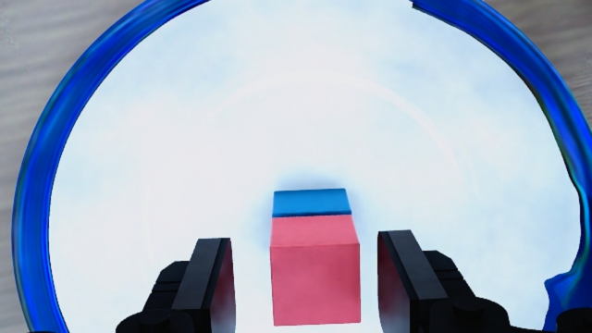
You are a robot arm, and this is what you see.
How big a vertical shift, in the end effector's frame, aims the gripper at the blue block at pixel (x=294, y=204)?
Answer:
7 mm up
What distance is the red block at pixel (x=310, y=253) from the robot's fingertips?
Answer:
10 mm
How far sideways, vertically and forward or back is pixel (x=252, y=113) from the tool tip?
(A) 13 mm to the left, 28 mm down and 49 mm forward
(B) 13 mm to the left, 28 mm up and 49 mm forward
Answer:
(B) 13 mm to the left, 28 mm up and 49 mm forward
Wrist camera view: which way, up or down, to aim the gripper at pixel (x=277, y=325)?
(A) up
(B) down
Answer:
(B) down
